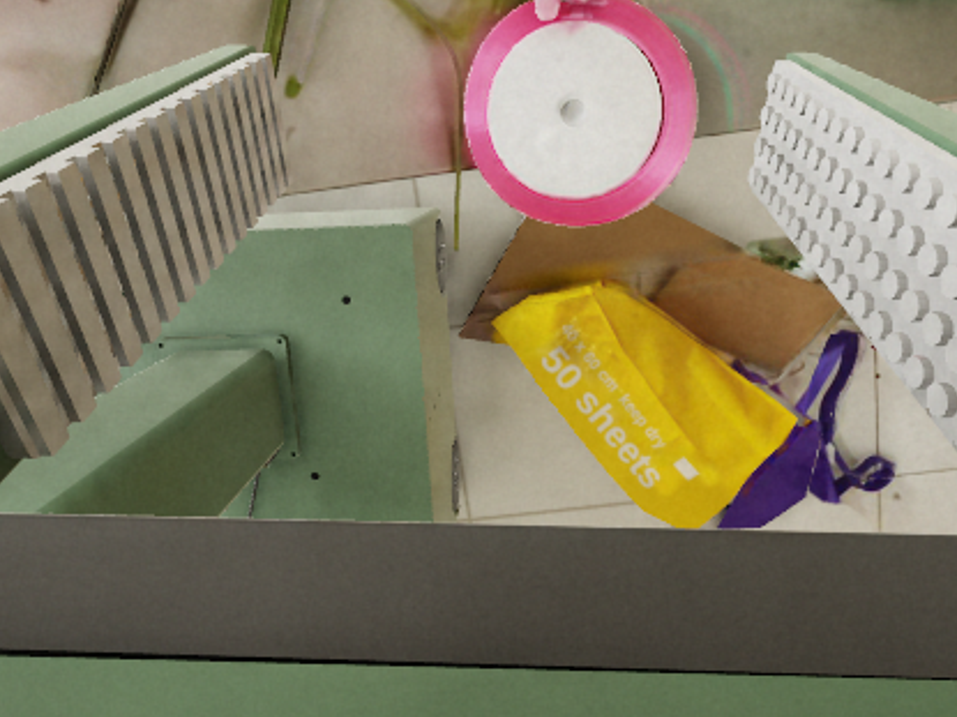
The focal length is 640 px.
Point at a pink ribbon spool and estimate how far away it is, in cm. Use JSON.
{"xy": [614, 121], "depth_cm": 21.6}
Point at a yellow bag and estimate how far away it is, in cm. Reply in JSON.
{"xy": [612, 383], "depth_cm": 105.1}
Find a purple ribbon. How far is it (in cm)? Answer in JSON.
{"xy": [764, 496], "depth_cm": 120.4}
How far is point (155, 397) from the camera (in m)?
0.693
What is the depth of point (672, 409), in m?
1.067
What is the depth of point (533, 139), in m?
0.218
